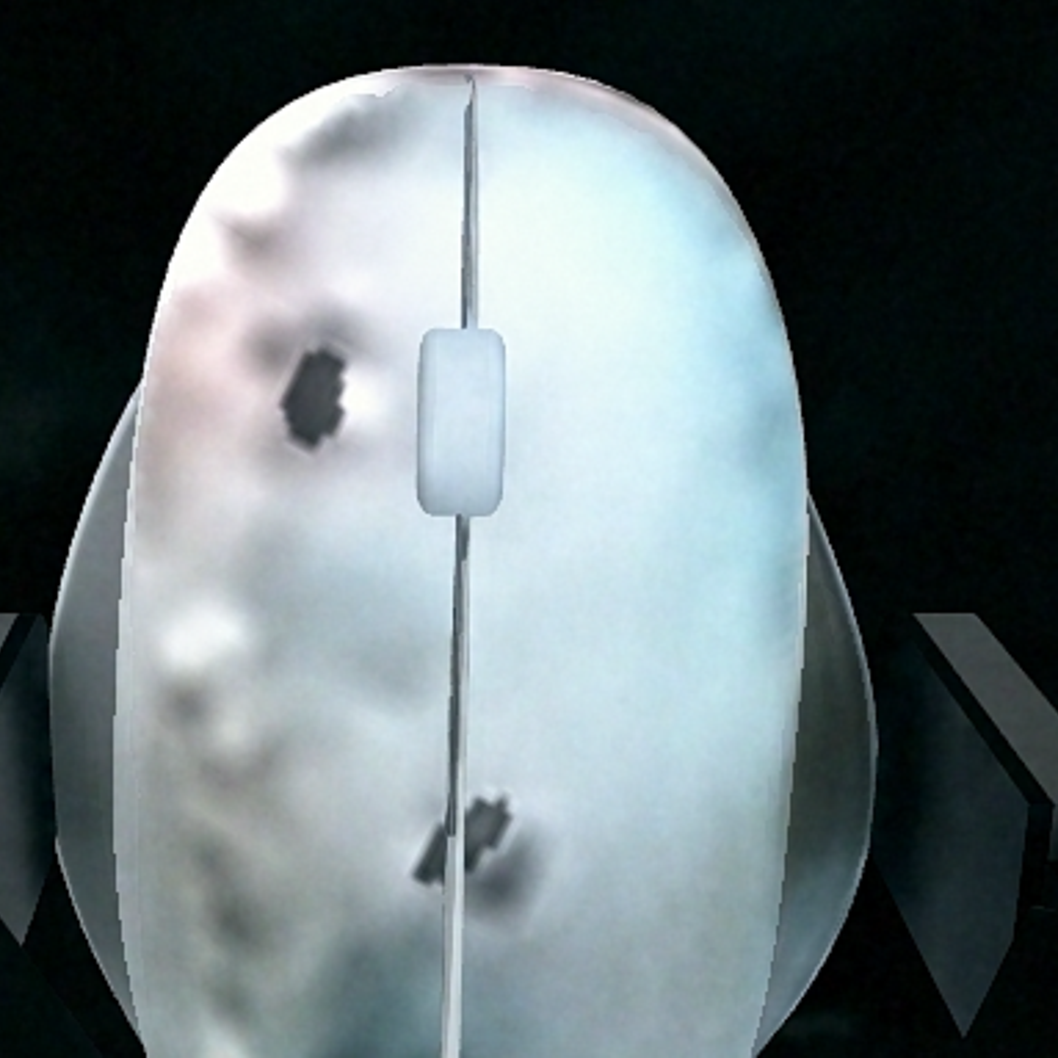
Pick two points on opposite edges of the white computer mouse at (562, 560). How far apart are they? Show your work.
Actual span: about 6.1 cm
Edge pixels: (66, 560), (833, 560)
Apparent span = 833 - 66 = 767 px
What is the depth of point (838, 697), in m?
0.148
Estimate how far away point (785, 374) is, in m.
0.127
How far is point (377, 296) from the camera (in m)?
0.125
